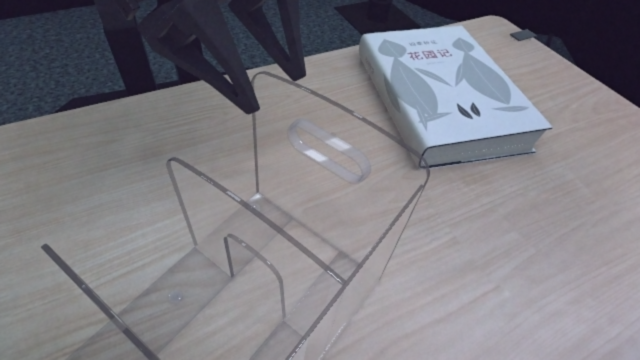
Question: Which is closer to the camera if you compare the point at (257, 1) and the white hardcover book at pixel (463, 110)?
Answer: Of the point at (257, 1) and the white hardcover book at pixel (463, 110), the camera is closer to the point at (257, 1).

Question: I'd like the distance from the camera to the point at (109, 32).
Answer: Seen from the camera, the point at (109, 32) lies at a depth of 0.602 m.

Question: How far is the point at (257, 55) from where the picture was taken?
Answer: The distance between the lens and the point at (257, 55) is 1.630 m.

Question: distance the point at (142, 80) and the white hardcover book at pixel (463, 110)
Answer: A string stretched from the point at (142, 80) to the white hardcover book at pixel (463, 110) would measure 0.556 m.

Question: Along the viewing direction, how far away is the point at (17, 61)?
Answer: Relative to the camera, the point at (17, 61) sits at a depth of 1.480 m.

Question: Quick one: depth of the point at (142, 80)?
Answer: Seen from the camera, the point at (142, 80) lies at a depth of 0.683 m.

Question: How much is the distance from the point at (109, 32) to the point at (257, 1)?
Answer: The direct distance between the point at (109, 32) and the point at (257, 1) works out to 0.454 m.

Question: What's the camera depth reading for the point at (470, 91)?
Answer: From the viewpoint of this photo, the point at (470, 91) is 0.438 m away.

